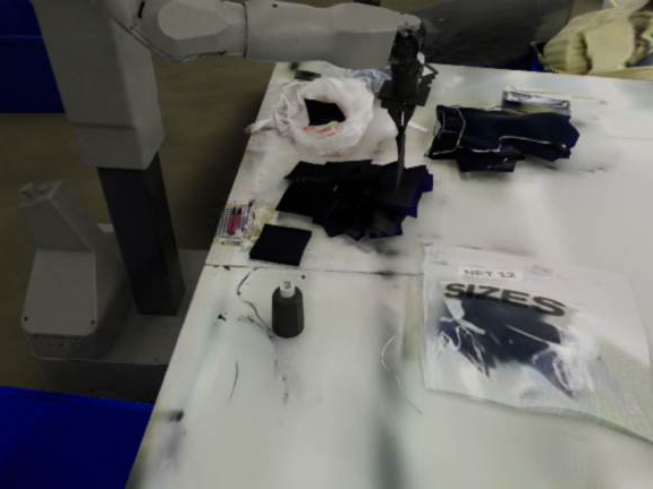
From the dark fabric panel @ 484,123 to the white plastic bag @ 354,109 it is 0.38 m.
Between the spot at pixel 336,37 and the white plastic bag @ 354,109, the object deeper in the scene is the white plastic bag @ 354,109.
In this image, the depth of the spot at pixel 36,254 is roughly 1.71 m.
From the spot at pixel 36,254 to the spot at pixel 474,224 it is 1.22 m.
The camera is separated from the spot at pixel 460,323 by 1.09 m.
The camera sees the dark fabric panel @ 484,123 at a depth of 1.61 m.
